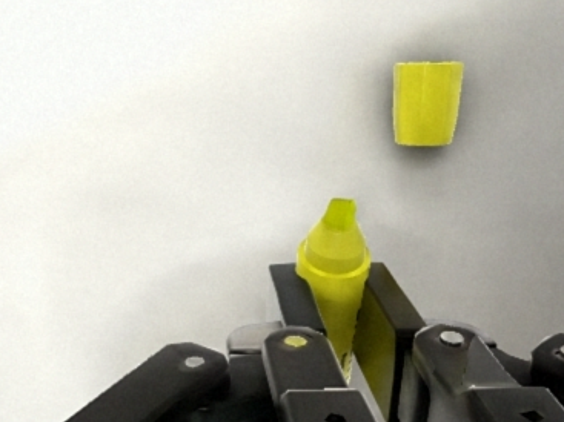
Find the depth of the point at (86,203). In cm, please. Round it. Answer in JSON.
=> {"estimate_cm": 22}
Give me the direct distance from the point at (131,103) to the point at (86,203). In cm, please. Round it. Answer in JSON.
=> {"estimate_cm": 4}
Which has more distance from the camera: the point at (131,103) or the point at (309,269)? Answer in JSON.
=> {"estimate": "point at (131,103)"}
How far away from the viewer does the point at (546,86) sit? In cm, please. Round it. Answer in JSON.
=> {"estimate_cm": 24}
